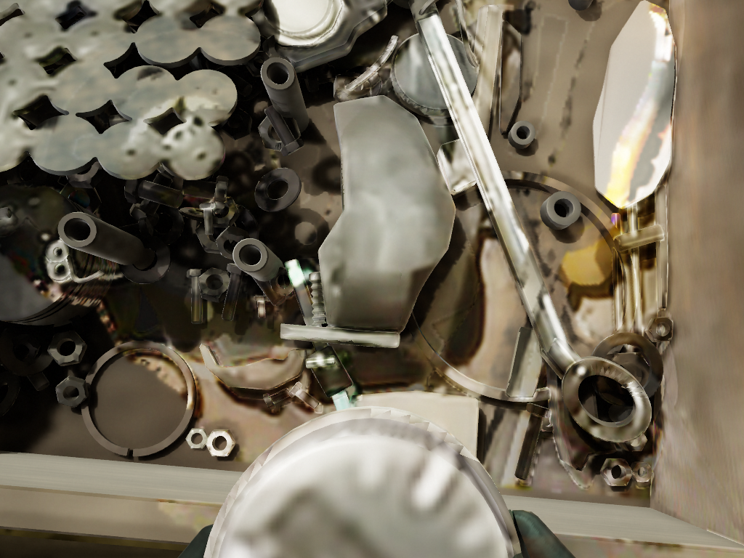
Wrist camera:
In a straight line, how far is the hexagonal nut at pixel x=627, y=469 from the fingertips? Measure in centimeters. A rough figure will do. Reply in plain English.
From the end effector fingertips to the hexagonal nut at pixel x=627, y=469 it is 22 cm.
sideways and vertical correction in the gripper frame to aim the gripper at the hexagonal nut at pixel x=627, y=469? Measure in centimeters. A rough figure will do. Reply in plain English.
In gripper coordinates, pointing the fingers straight at the hexagonal nut at pixel x=627, y=469 calls for a shift of 10 cm to the right and 12 cm down.
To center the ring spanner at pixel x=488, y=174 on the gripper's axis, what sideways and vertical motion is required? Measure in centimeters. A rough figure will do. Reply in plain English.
The in-plane displacement from the gripper axis to the ring spanner at pixel x=488, y=174 amounts to 5 cm to the right and 2 cm down.
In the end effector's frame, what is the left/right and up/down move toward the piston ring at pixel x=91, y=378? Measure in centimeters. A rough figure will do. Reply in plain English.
In gripper coordinates, pointing the fingers straight at the piston ring at pixel x=91, y=378 calls for a shift of 10 cm to the left and 9 cm down.
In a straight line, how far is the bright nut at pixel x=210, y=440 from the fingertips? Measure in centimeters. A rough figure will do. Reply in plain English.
From the end effector fingertips to the bright nut at pixel x=210, y=440 it is 21 cm.
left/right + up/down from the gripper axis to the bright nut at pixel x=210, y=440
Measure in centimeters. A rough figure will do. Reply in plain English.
The alignment correction needed for the bright nut at pixel x=210, y=440 in the tool frame is 6 cm to the left and 11 cm down.
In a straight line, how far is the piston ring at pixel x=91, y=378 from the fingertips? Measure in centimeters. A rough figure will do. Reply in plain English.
From the end effector fingertips to the piston ring at pixel x=91, y=378 it is 23 cm.
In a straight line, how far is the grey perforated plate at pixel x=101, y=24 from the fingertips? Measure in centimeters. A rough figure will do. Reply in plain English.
From the end effector fingertips to the grey perforated plate at pixel x=101, y=24 it is 24 cm.
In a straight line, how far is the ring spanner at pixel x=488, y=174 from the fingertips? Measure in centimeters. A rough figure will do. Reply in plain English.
From the end effector fingertips to the ring spanner at pixel x=488, y=174 it is 21 cm.
